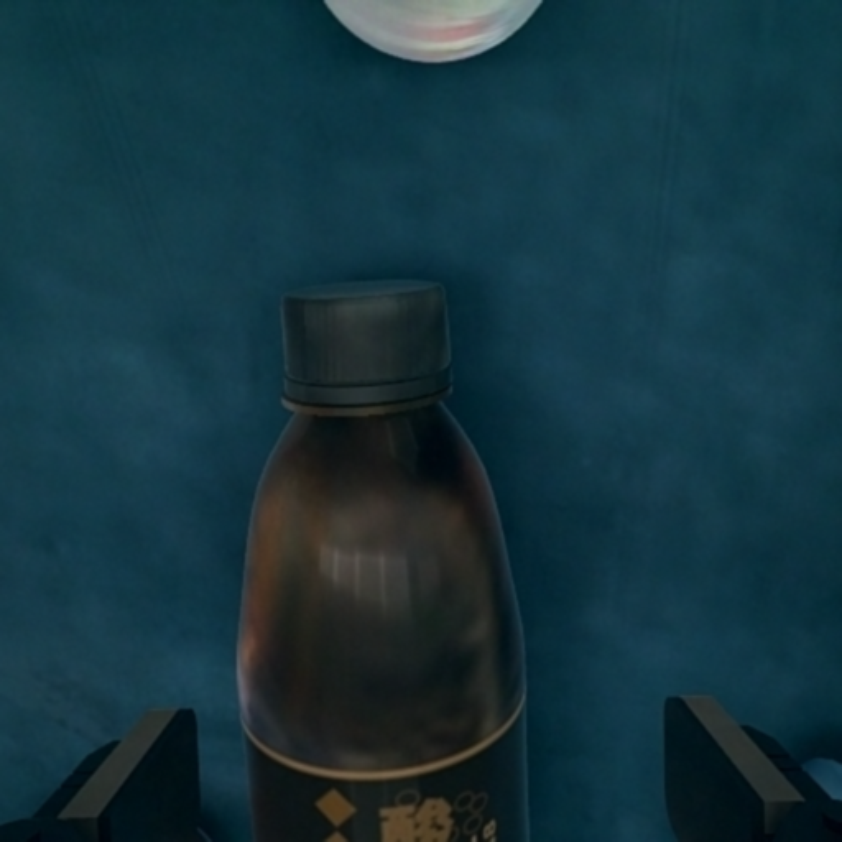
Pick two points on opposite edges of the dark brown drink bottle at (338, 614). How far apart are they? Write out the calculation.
Physical size ~ 5.2 cm
Edge pixels: (240, 617), (519, 611)
Size in pixels = sqrt((519 - 240)**2 + (617 - 611)**2) = 279 px
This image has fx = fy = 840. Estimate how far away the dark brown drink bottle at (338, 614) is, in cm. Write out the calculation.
Distance from the camera = focal length * physical size / size in pixels = 840 * 5.2 / 279 = 15.7 cm
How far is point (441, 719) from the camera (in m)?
0.147
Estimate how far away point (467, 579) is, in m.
0.149
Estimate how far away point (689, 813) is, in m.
0.126
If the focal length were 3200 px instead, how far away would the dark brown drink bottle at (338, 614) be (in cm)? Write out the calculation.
Distance from the camera = focal length * physical size / size in pixels = 3200 * 5.2 / 279 = 59.6 cm
